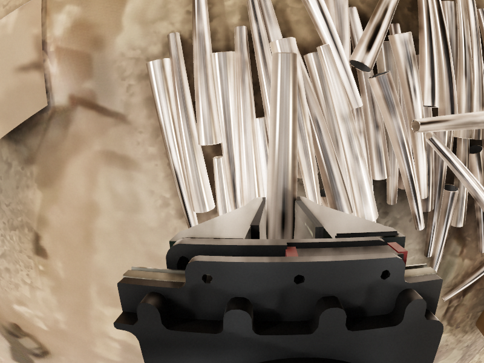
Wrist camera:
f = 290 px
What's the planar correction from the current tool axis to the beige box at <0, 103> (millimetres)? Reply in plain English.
Correction is 283mm left and 97mm up.

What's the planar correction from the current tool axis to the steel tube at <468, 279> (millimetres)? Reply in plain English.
Correction is 280mm right and 137mm down.

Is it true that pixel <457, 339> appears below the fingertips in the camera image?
Yep.

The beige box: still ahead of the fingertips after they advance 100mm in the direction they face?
Nope.

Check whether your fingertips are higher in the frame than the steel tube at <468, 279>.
Yep.

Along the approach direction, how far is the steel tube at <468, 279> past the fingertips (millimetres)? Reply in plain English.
Close to 158mm.

